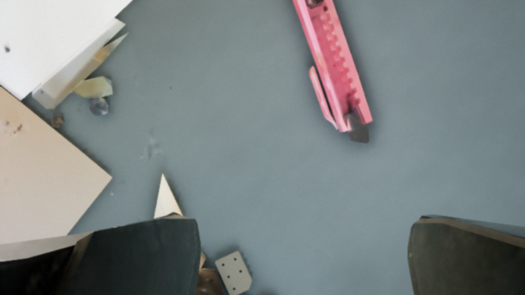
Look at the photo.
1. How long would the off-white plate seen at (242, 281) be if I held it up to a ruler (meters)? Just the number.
0.018
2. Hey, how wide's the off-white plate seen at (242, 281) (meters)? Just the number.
0.012
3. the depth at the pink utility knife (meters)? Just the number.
0.223
